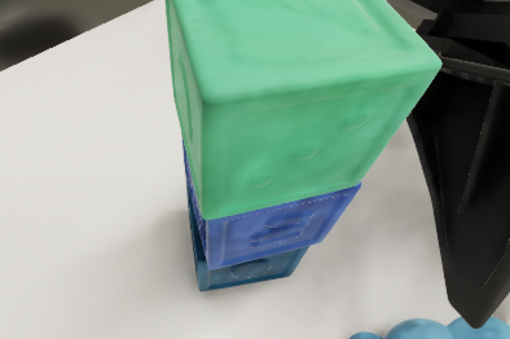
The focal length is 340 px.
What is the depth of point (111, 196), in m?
0.226
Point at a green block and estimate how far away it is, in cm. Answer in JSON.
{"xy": [269, 118], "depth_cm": 7.4}
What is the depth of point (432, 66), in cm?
7.4
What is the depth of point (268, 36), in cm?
7.6
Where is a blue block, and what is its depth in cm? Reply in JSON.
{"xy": [263, 230], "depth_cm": 12.9}
